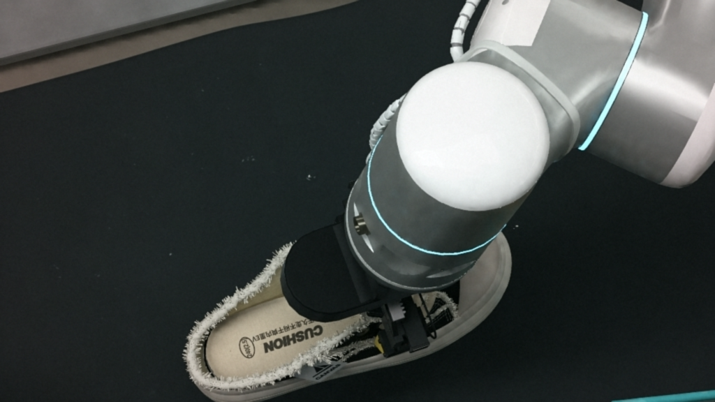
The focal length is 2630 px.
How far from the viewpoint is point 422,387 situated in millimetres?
2241

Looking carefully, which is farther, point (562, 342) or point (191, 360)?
point (562, 342)

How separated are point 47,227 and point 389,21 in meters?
0.35

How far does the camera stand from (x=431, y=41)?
2310 mm

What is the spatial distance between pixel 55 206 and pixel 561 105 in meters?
0.71

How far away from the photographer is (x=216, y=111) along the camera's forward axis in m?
2.29

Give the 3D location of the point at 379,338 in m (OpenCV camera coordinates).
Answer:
(0.017, 0.105, 1.997)

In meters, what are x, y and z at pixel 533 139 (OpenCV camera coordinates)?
(0.109, -0.038, 1.634)

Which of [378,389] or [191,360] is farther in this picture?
[378,389]

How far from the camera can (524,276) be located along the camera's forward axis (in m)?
2.26

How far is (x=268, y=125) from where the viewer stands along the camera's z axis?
7.517 feet

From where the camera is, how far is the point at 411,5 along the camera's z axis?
2317 mm

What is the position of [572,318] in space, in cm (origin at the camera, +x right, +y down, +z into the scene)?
(18.4, 10.1, 225.6)

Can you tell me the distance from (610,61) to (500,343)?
0.58 meters

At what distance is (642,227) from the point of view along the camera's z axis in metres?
2.27

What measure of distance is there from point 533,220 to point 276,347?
31.2cm

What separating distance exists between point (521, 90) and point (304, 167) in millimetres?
658

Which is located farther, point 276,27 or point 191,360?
point 276,27

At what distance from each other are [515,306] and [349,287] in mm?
394

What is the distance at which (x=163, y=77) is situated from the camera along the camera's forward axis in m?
2.30

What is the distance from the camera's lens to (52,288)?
225.6 centimetres
